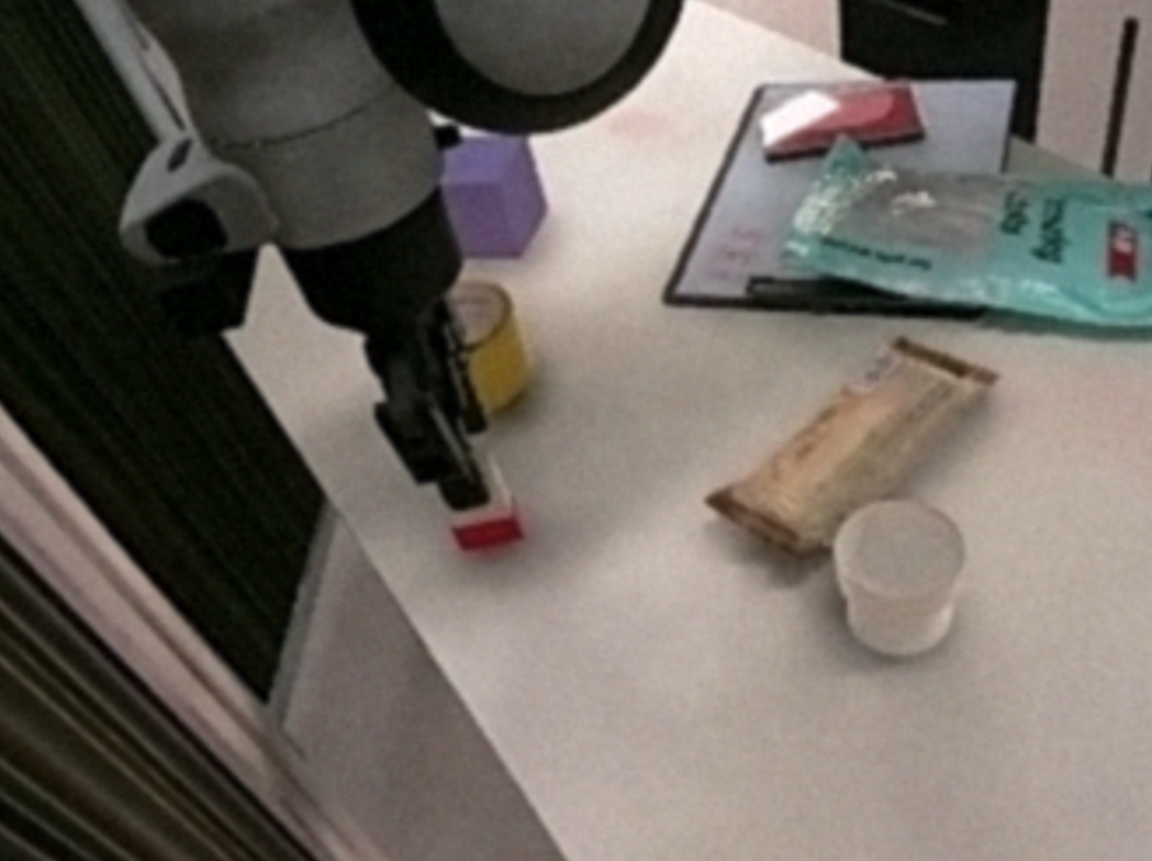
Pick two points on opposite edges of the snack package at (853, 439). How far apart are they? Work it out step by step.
Physical size: about 6.2 cm
Opposite edges: (823, 404), (892, 486)
Size in pixels = sqrt((892 - 823)^2 + (486 - 404)^2) = 107 px
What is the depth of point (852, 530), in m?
0.493
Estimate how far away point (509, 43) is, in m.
0.294
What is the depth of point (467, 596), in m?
0.582
